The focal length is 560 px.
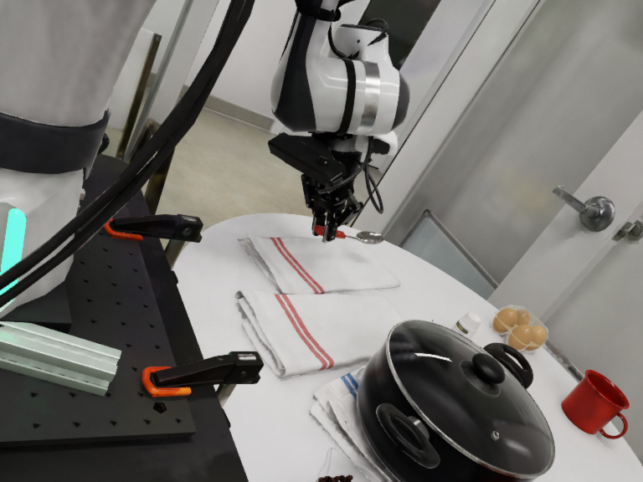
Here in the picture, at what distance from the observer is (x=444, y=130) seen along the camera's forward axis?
1.955 metres

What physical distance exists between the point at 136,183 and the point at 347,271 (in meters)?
0.785

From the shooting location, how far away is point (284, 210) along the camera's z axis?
290.0 cm

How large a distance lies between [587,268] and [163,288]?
119.9cm

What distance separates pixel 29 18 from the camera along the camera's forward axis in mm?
305

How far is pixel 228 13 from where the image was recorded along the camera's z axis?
0.255m

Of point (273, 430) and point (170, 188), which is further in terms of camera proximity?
point (170, 188)

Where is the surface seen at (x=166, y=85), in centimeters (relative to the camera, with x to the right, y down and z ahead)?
(-46.7, -46.7, 166.9)

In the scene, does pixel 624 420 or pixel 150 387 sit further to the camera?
pixel 624 420

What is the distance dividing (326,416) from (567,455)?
18.40 inches

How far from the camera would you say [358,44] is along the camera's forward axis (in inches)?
29.47

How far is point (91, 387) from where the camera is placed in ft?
1.318

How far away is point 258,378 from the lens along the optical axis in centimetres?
49.2

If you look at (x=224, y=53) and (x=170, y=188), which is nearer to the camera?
(x=224, y=53)

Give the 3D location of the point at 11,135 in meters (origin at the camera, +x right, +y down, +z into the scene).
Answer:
(-0.187, -0.064, 0.335)

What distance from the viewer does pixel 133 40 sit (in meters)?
0.362

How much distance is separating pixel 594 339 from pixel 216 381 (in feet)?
4.546

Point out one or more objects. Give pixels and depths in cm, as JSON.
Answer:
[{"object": "red cup", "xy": [582, 400], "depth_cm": 99.6}, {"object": "red handled spoon", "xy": [362, 236], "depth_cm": 106.4}, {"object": "white cloth", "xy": [346, 329], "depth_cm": 86.3}, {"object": "clear measuring cup", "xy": [347, 467], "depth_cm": 53.5}, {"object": "glass lid", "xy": [484, 409], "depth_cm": 64.0}]
